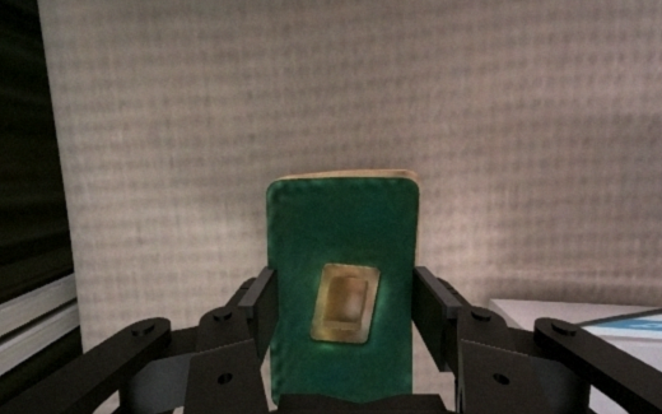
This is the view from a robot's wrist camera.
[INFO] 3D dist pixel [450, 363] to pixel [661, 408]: 0.043m
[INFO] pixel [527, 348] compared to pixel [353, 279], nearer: Pixel [527, 348]
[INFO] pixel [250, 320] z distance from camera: 0.082m
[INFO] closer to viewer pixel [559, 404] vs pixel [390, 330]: Pixel [559, 404]
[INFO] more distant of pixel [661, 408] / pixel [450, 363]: Pixel [450, 363]
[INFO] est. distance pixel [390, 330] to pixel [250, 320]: 0.064m
